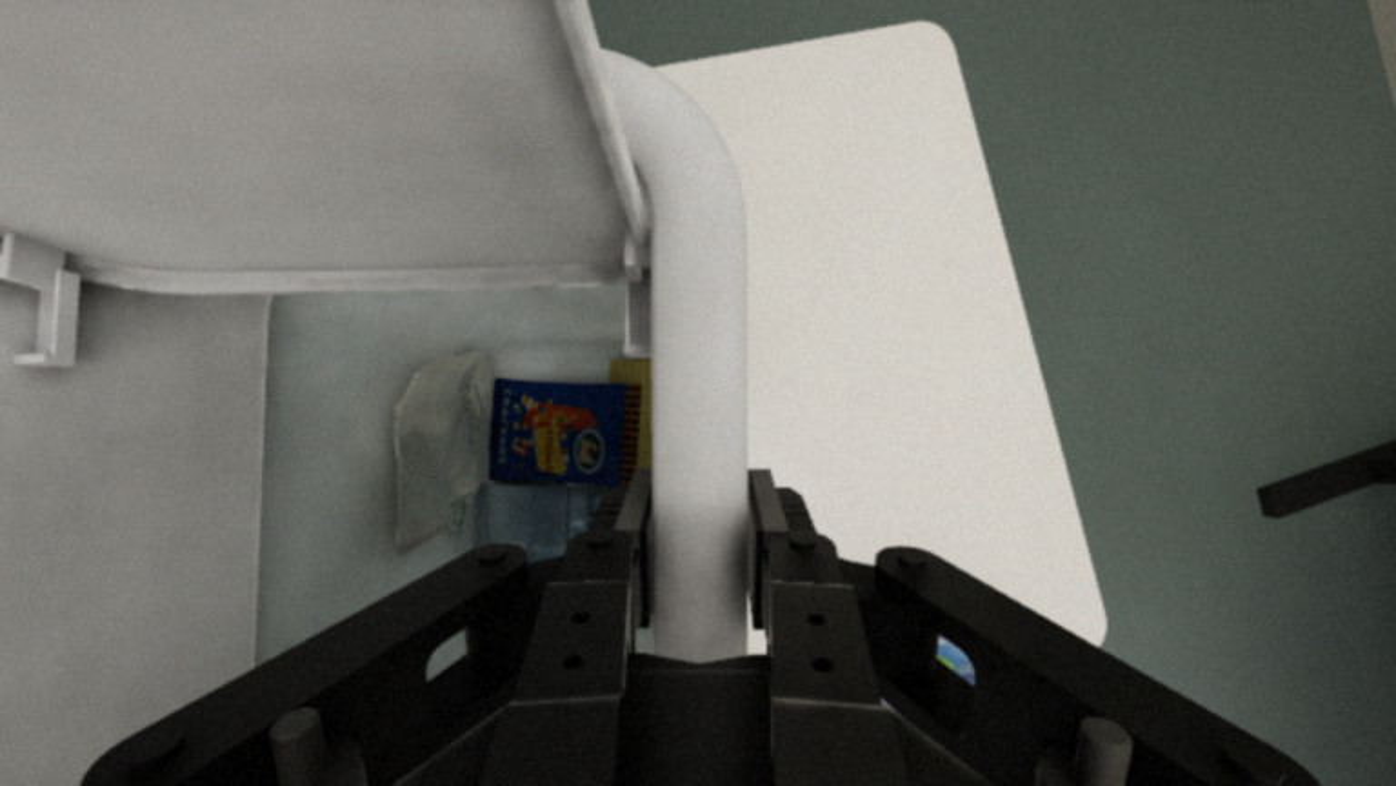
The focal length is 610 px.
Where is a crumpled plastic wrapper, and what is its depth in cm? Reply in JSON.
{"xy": [458, 406], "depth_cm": 39.1}
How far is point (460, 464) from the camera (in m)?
0.39
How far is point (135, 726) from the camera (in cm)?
17.3
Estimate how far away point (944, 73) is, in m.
0.55
